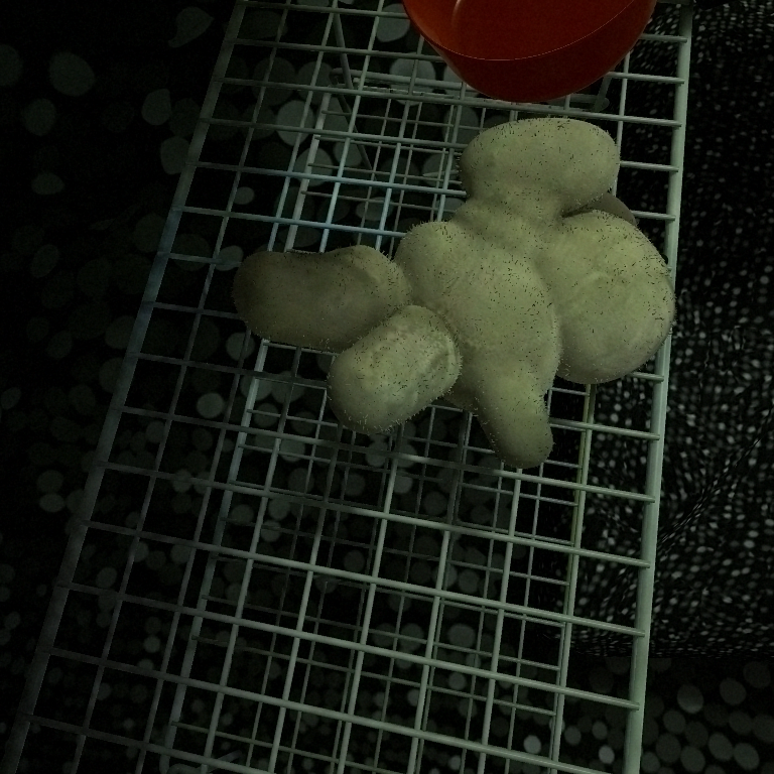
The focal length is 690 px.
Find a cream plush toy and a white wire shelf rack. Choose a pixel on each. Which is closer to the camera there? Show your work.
Cream plush toy: pixel (492, 303), depth ≈ 26.0 cm
White wire shelf rack: pixel (510, 615), depth ≈ 46.3 cm
Comparison: 26.0 < 46.3
Answer: cream plush toy
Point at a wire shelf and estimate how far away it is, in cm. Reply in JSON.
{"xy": [639, 676], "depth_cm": 27.4}
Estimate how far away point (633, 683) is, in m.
0.274
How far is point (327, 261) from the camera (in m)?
0.267
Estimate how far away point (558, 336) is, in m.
0.270
